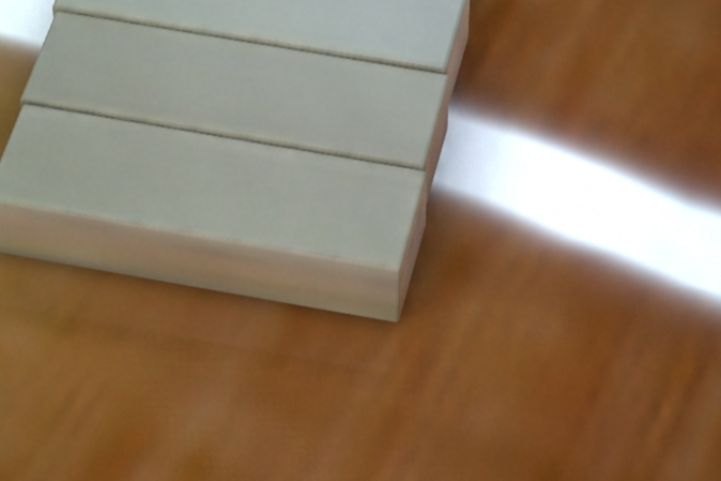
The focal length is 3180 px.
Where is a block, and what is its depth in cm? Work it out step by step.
Location: (350, 118)
Edges: (42, 45), (443, 141)
Size in pixels = sqrt((443 - 42)**2 + (141 - 45)**2) = 412 px
Actual size ~ 7.7 cm
Depth = focal length * actual size / size in pixels = 3180 * 7.7 / 412 = 59.4 cm
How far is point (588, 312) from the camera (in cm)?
56.2
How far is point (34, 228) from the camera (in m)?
0.564
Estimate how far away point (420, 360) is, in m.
0.555
